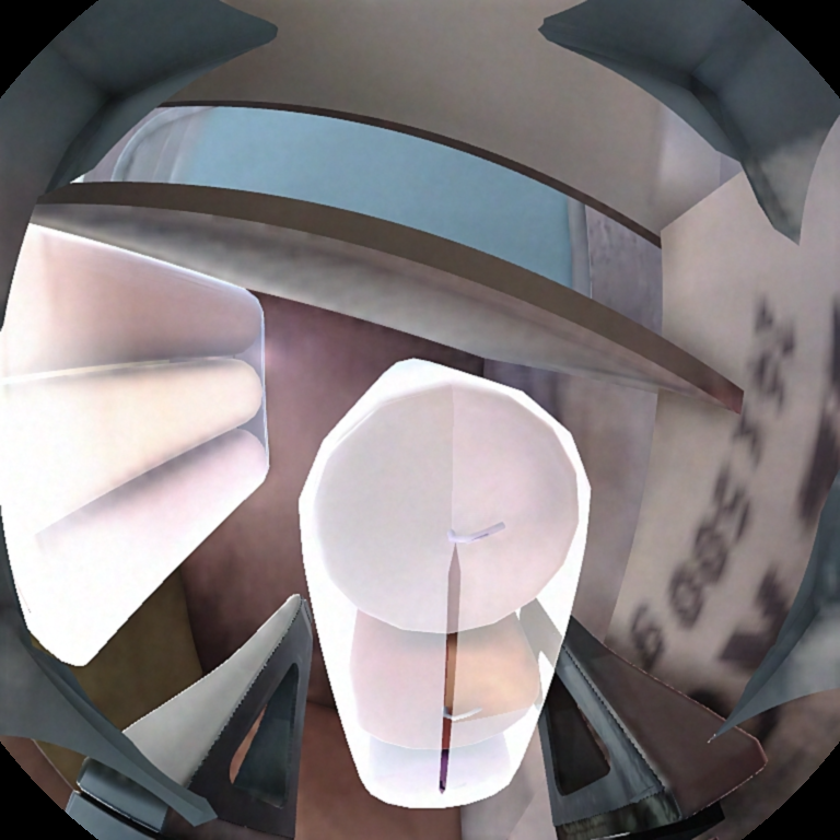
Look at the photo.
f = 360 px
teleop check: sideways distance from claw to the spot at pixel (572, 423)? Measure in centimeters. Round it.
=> Looks like 5 cm to the right.
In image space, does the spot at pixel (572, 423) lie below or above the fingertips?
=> The spot at pixel (572, 423) appears above the fingertips in the photo.
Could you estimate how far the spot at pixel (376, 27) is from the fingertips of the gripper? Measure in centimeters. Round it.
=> Looks like 15 cm.
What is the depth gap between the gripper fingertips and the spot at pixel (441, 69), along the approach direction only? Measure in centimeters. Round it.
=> 1 cm.
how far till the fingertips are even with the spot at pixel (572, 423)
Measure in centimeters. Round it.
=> 4 cm more.
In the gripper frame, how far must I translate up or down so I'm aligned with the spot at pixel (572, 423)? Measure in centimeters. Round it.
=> Just 4 cm up.
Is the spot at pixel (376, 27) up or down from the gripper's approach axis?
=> Move the gripper up.
